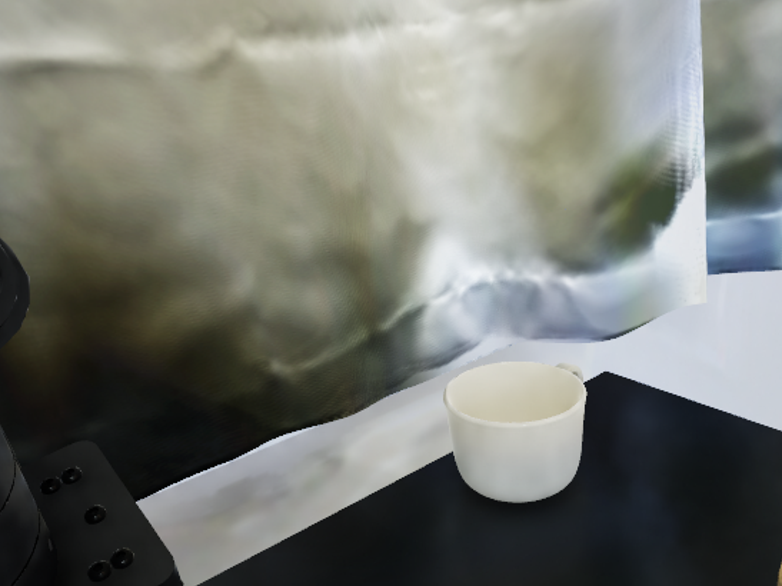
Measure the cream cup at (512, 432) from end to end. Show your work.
Physical span ≈ 8.3 cm
Edge pixels: (450, 432), (583, 432)
Span in the image = 583 − 450 = 133 px
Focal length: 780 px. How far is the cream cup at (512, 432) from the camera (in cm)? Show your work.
Distance from the camera = focal length × physical span / span in the image = 780 × 8.3 / 133 = 48.7 cm
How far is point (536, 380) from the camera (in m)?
0.534
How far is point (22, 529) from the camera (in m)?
0.180
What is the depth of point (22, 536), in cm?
17.9
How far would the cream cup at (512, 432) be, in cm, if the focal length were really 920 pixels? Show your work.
Distance from the camera = focal length × physical span / span in the image = 920 × 8.3 / 133 = 57.4 cm
